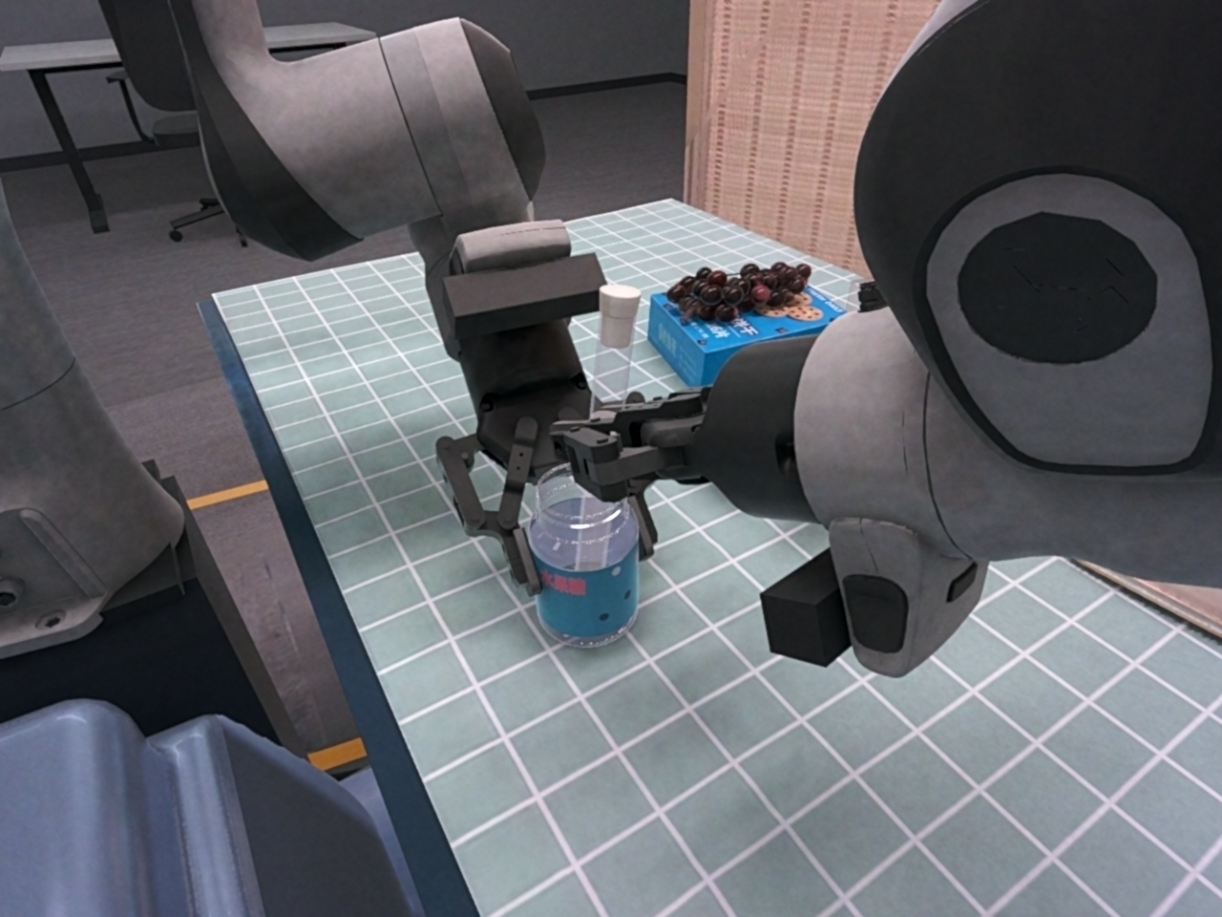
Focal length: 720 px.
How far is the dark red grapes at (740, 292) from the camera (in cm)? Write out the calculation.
Real size ≈ 13.8 cm
Opposite edges: (667, 298), (805, 287)
Apparent size = √((805 − 667)² + (298 − 287)²) = 138 px
Depth = focal length × real size / apparent size = 720 × 13.8 / 138 = 72.0 cm
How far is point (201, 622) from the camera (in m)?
0.522
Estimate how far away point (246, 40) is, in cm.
36.8
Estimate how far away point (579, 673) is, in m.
0.428
